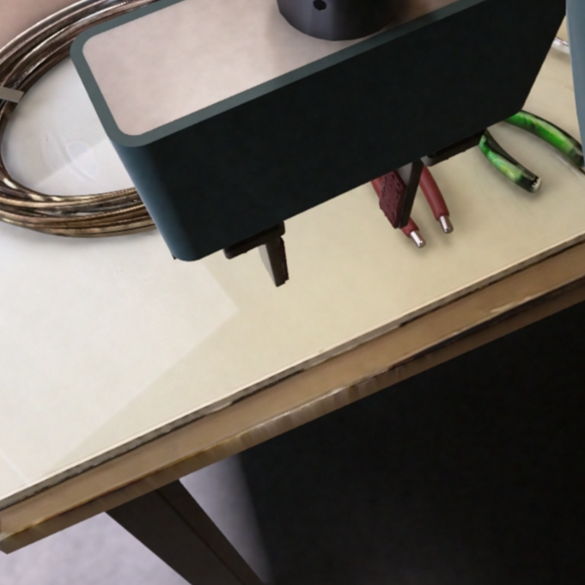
> Measure the red handled pliers at 435,200 to the green handled pliers at 551,135, straight line. Report lengths in millimeters. Reply in plain English.
approx 121 mm
> For this photo, is the green handled pliers at 551,135 or the spot at pixel 275,155 closer to the camera? Reply in plain English.
Pretty sure it's the spot at pixel 275,155.
> Is the spot at pixel 489,356 nearer the camera than the red handled pliers at 435,200, or is it the reverse? Reply in plain English.
The red handled pliers at 435,200, I think.
> What distance is the spot at pixel 582,503 from the camera at, in millimeters? Reply in plain English.
That's 915 mm.
